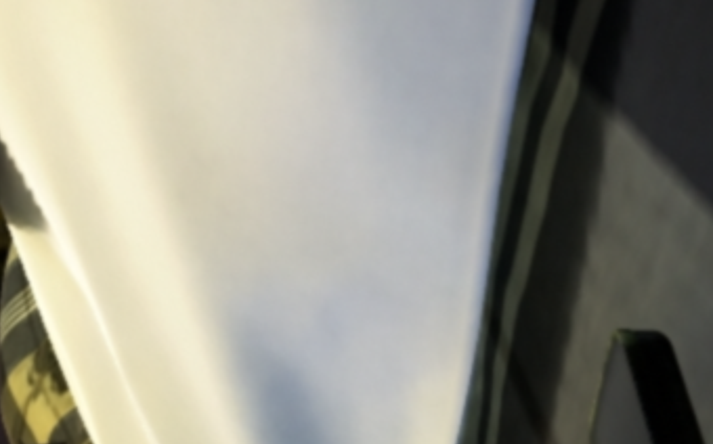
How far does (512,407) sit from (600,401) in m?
0.10

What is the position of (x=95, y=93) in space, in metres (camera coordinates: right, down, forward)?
(-0.053, -0.026, 0.217)

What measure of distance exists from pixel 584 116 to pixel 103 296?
0.450 feet

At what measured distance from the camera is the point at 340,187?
0.19 metres

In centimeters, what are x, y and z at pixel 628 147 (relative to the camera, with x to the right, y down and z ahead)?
(4.2, -1.2, 17.1)

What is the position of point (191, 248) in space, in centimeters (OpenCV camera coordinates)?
(-3.2, 0.5, 21.2)

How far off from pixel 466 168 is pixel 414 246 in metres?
0.02

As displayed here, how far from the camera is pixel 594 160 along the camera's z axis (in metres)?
0.18

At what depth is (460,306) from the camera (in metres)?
0.20

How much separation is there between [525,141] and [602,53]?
0.111ft

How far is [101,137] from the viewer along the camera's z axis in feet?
0.74

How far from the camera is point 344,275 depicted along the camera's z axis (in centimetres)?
20.1

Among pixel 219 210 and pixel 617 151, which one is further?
pixel 219 210

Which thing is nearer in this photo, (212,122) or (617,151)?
(617,151)

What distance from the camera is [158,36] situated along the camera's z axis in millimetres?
194

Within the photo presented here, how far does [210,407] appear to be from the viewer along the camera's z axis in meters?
0.25

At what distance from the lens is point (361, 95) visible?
175 millimetres

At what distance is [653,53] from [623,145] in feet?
0.06

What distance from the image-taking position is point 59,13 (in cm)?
21.7
